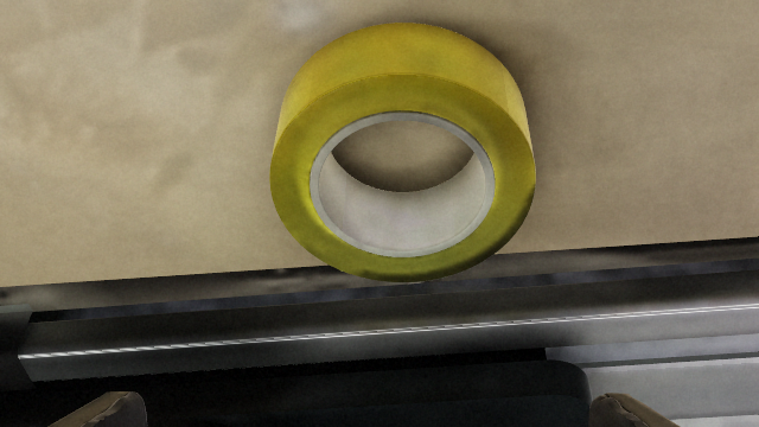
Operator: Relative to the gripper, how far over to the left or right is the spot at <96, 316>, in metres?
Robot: 0.072 m to the left.
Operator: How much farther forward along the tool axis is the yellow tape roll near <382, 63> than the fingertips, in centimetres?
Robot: 4.0 cm.
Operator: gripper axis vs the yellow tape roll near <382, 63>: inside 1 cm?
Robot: No.
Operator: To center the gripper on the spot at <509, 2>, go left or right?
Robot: Right.
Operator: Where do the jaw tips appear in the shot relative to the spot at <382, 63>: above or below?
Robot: Below.
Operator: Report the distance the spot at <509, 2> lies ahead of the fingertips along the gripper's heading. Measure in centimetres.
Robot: 5.5 cm.
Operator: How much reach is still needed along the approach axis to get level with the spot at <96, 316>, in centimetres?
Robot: 6.6 cm.
